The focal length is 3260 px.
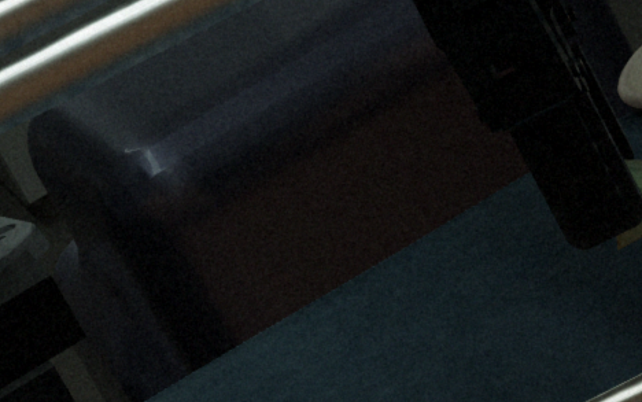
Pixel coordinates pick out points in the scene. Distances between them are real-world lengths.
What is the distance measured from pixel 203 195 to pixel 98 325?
0.503 ft

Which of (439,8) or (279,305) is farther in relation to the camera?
(279,305)

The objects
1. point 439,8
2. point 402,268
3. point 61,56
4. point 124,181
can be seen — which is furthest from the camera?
point 124,181

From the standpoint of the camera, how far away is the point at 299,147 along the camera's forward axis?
3.918ft

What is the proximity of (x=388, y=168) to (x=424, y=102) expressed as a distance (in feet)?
0.091

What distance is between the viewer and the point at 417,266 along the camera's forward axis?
1.018 m

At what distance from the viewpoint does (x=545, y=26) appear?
78.8 centimetres

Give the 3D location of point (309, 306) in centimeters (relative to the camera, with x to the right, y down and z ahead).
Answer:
(-0.4, 3.3, 103.5)

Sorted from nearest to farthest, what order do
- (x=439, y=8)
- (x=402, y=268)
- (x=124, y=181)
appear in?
(x=439, y=8), (x=402, y=268), (x=124, y=181)

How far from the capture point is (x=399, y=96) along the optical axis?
120.1cm

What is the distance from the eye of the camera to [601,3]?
1.228 meters

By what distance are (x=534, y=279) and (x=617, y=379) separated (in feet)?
0.334

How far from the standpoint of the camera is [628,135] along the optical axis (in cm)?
103.2

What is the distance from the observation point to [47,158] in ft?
4.304

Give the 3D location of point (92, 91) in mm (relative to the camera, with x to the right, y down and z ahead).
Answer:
(-91, -44, 1303)

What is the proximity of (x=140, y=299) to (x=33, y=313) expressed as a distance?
0.382ft

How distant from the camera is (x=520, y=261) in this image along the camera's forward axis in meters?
0.977

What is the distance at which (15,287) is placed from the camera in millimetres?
1129

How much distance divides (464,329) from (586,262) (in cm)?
4.1

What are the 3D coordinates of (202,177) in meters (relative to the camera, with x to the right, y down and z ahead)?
(-0.043, -0.008, 1.188)

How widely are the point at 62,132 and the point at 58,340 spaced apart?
18.3 centimetres

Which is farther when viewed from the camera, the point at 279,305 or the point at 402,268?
the point at 279,305
